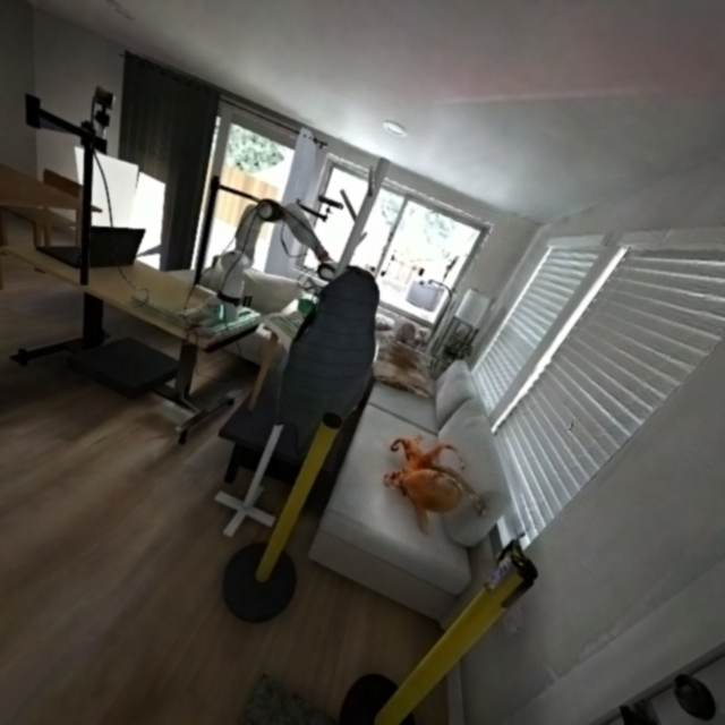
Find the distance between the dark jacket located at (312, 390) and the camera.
1.18 metres
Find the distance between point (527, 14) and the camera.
1.02 metres
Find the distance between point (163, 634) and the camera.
1.16 metres
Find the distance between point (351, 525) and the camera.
1.39 metres
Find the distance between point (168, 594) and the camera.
1.27 metres
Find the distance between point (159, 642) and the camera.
1.14 metres
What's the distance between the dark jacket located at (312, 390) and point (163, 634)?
1.05 metres
